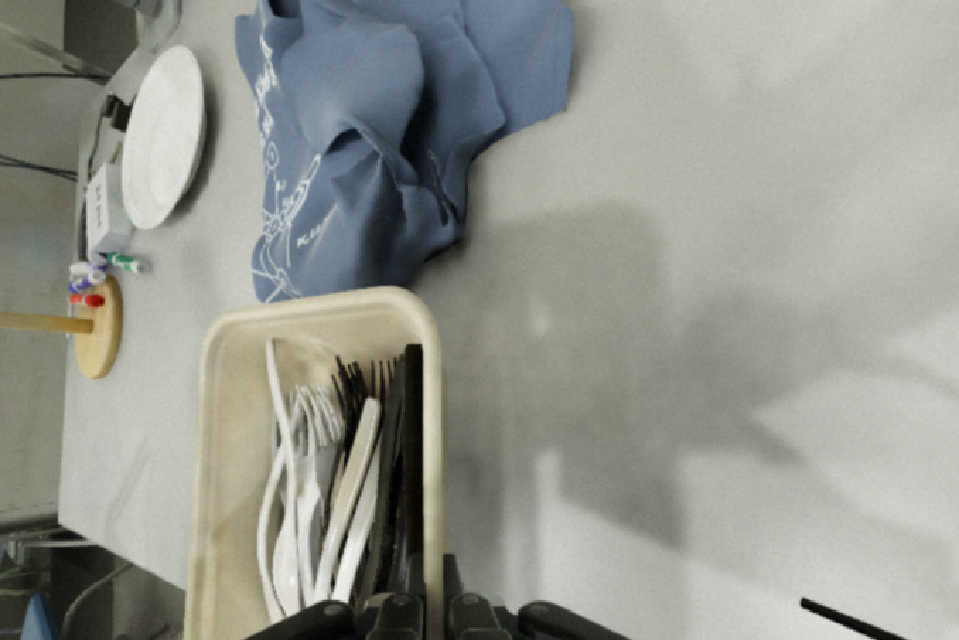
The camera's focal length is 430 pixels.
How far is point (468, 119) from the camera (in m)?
0.286
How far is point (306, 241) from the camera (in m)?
0.322
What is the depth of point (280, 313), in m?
0.195
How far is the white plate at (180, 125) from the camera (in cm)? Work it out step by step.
True size ≈ 22.3 cm
Opposite edges: (146, 229), (183, 47)
Size in pixels = √((183 − 146)² + (229 − 47)²) = 186 px
Depth = focal length × true size ÷ size in pixels = 430 × 22.3 ÷ 186 = 51.6 cm
